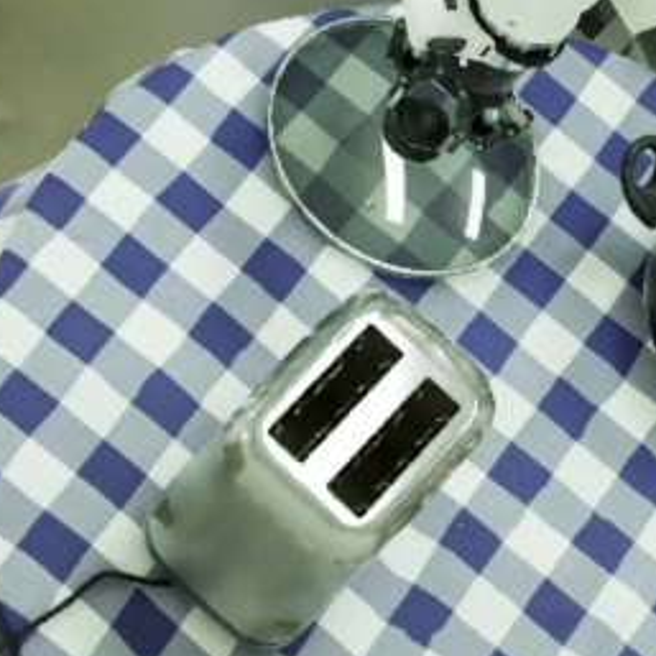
How far does the silver toaster at (269, 481) sit from the point at (361, 312)? They're about 0.5 feet apart.
Depth estimate for the silver toaster at (269, 481), please. It's roughly 7.4 feet from the lens.
Looking at this photo, what's the depth of the point at (113, 335)? The camera is 8.1 feet from the point at (113, 335).
The point at (169, 478) — depth? Around 8.0 feet.
Now find how far the point at (233, 468) is from the point at (169, 478). They're about 0.6 feet apart.
Report the point-to-point distance between the point at (113, 335) and the point at (379, 539). Around 1.1 feet, point to point.
Report the depth value at the point at (379, 539). Looks like 7.5 feet.
Looking at this photo, what's the depth of the point at (361, 312)? It's about 7.7 feet away.
